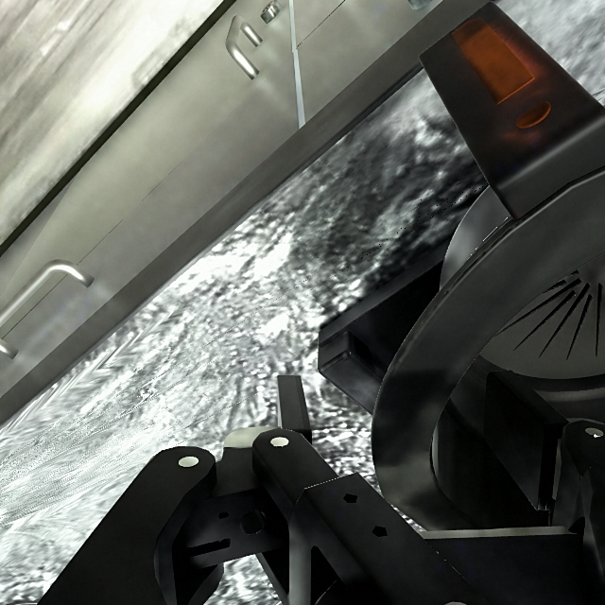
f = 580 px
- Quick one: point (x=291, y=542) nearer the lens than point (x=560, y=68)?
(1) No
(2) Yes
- (2)
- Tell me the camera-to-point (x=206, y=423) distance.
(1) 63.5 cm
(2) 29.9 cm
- (2)
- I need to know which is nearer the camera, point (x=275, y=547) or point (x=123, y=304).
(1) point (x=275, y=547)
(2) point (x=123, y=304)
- (1)
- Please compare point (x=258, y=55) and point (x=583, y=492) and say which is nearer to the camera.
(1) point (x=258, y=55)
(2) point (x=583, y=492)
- (2)
